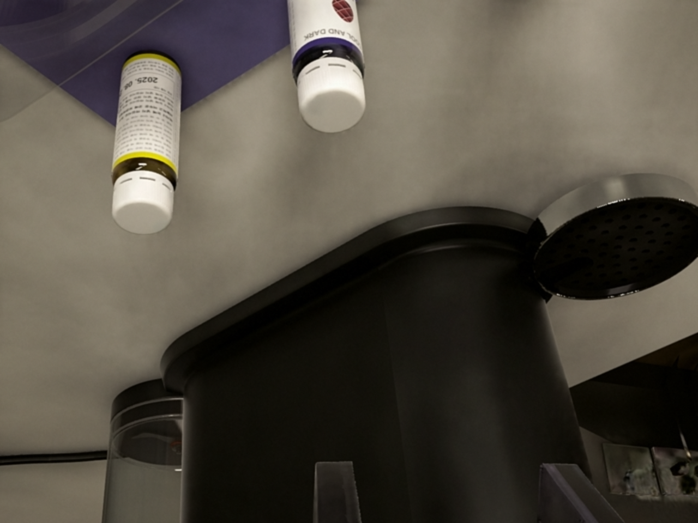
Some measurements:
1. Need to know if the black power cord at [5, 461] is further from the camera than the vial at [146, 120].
yes
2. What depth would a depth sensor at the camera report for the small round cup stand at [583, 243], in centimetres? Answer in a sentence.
That's 42.1 cm.
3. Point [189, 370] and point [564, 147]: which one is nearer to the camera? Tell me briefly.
Point [564, 147].
